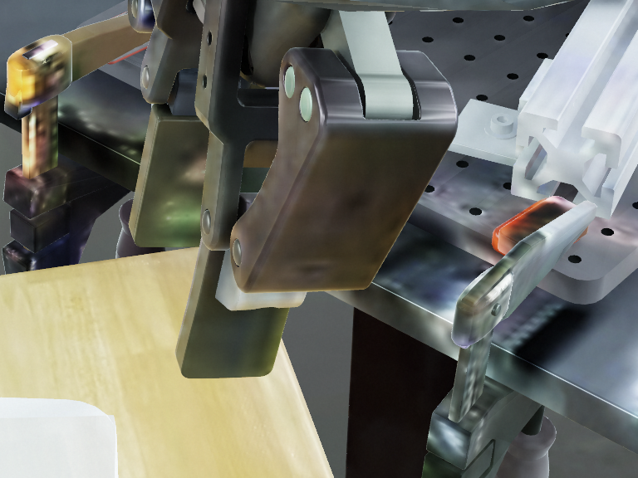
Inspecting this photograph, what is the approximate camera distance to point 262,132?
1.227ft

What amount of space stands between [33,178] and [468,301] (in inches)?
10.27

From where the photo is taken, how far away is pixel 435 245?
0.80 metres

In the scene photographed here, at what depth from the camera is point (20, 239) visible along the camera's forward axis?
2.945 feet

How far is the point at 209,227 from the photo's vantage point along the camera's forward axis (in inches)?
15.03

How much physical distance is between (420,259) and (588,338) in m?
0.08

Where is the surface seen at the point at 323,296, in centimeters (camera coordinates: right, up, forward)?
(0.5, -6.1, 197.4)

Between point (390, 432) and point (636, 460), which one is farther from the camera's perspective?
point (636, 460)

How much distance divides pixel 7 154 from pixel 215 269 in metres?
1.81

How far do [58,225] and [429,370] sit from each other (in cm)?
21.2

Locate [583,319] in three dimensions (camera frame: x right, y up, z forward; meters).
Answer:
(0.109, -0.033, 0.763)

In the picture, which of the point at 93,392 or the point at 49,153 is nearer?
the point at 93,392

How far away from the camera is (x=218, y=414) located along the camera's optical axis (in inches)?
28.62

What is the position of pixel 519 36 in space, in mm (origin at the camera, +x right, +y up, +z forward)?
(99, 101, 920)

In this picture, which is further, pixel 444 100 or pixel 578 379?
pixel 578 379

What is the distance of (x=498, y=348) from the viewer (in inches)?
29.51

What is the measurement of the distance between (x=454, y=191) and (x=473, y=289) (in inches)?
4.33

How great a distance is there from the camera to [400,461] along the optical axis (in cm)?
102.4

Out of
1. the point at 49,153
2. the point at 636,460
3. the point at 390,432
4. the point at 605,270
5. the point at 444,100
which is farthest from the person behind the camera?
the point at 636,460

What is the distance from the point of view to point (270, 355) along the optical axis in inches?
16.30

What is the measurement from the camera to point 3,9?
95.1cm

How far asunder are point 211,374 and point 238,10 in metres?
0.09

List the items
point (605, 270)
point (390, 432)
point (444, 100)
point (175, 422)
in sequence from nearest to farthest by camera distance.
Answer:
1. point (444, 100)
2. point (175, 422)
3. point (605, 270)
4. point (390, 432)
